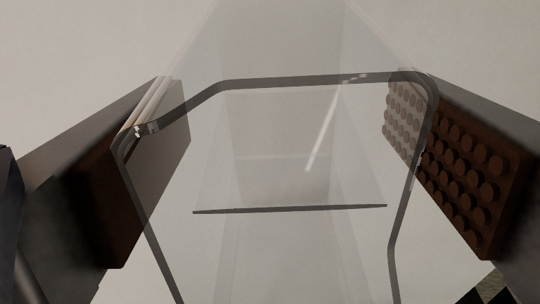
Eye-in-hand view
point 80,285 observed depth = 48 mm.
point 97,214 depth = 49 mm.
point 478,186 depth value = 52 mm.
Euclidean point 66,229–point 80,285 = 9 mm.
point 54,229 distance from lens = 43 mm.
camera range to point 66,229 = 45 mm.
